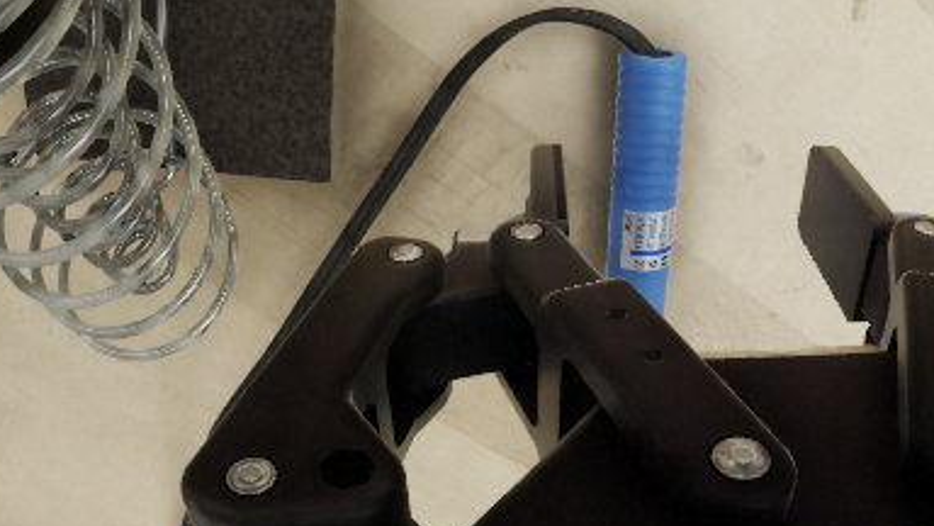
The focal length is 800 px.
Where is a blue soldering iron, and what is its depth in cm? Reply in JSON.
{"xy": [636, 259], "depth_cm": 19.6}
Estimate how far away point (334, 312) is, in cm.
10.1
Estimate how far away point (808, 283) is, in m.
0.226
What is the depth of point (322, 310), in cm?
10.1
